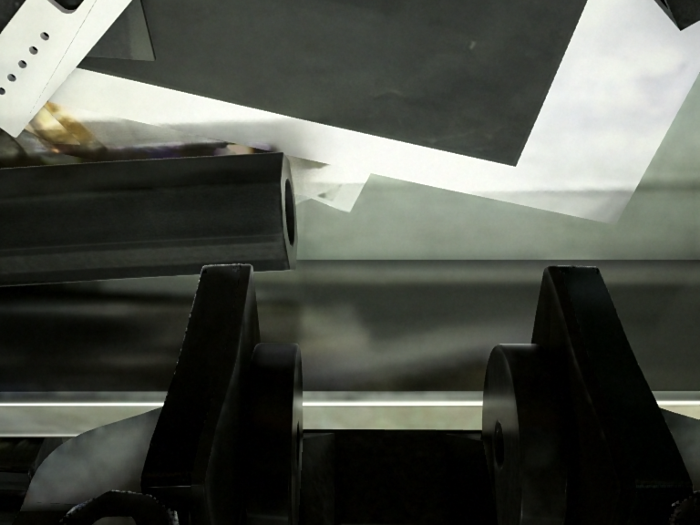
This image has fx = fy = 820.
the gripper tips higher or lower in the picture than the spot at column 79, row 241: lower
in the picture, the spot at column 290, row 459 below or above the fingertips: below
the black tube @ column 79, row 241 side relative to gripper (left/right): left
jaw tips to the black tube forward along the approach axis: 0.125 m
